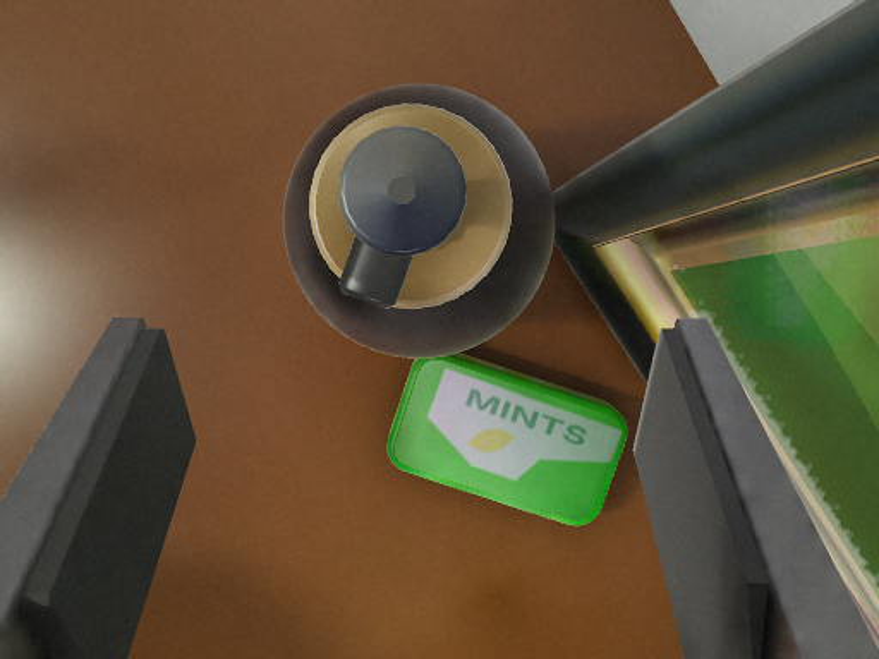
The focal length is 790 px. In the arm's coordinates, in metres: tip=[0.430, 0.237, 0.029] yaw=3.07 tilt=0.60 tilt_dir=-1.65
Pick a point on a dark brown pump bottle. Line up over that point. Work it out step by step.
Dark brown pump bottle: pixel (460, 184)
Spot straight below the gripper: (422, 333)
Offset right in the picture: about 0.007 m
Offset up in the picture: about 0.029 m
Picture right, in the arm's axes = (cos(yaw), sin(yaw)) = (cos(3.07), sin(3.07)) = (-0.997, 0.072)
Picture up, in the arm's axes = (-sin(yaw), cos(yaw)) = (-0.072, -0.997)
Move = offset right * picture right + offset up * picture up = 0.007 * (-0.997, 0.072) + 0.029 * (-0.072, -0.997) = (-0.009, -0.028) m
Goal = tip + move = (0.430, 0.237) + (-0.009, -0.028) = (0.421, 0.209) m
Length of the move = sqrt((-0.009)^2 + (-0.028)^2) = 0.029 m
Already lined up (within 0.02 m)? 0.029 >= 0.02, so no
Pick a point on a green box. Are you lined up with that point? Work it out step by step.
Green box: pixel (560, 469)
Spot straight below the gripper: (422, 333)
Offset right in the picture: about 0.052 m
Offset up in the picture: about -0.062 m
Picture right, in the arm's axes = (cos(yaw), sin(yaw)) = (cos(3.07), sin(3.07)) = (-0.997, 0.072)
Picture up, in the arm's axes = (-sin(yaw), cos(yaw)) = (-0.072, -0.997)
Move = offset right * picture right + offset up * picture up = 0.052 * (-0.997, 0.072) + (-0.062) * (-0.072, -0.997) = (-0.047, 0.066) m
Goal = tip + move = (0.430, 0.237) + (-0.047, 0.066) = (0.383, 0.303) m
Length of the move = sqrt((-0.047)^2 + 0.066^2) = 0.081 m
Lined up (within 0.02 m)? 0.081 >= 0.02, so no
